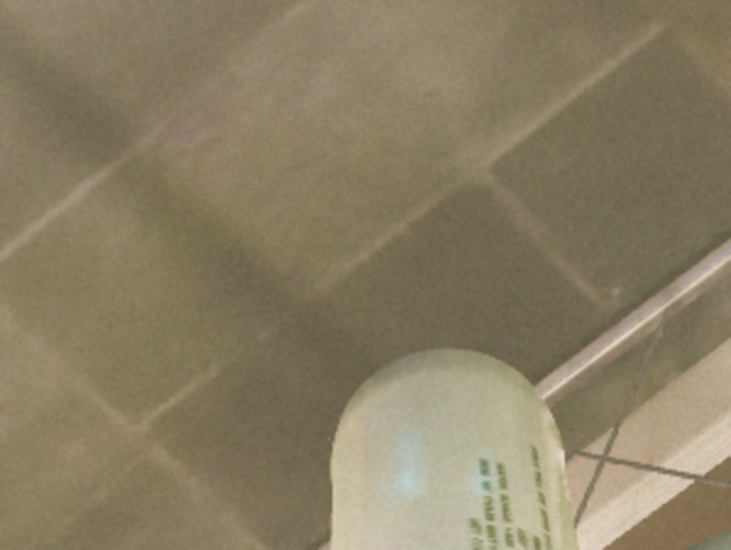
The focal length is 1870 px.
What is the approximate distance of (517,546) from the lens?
0.332 meters

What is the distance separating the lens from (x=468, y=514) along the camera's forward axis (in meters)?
0.337

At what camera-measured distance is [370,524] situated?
1.135ft

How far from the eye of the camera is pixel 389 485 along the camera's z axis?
35.2 centimetres

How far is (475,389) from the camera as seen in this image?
14.80 inches

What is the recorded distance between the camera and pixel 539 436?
0.374 m
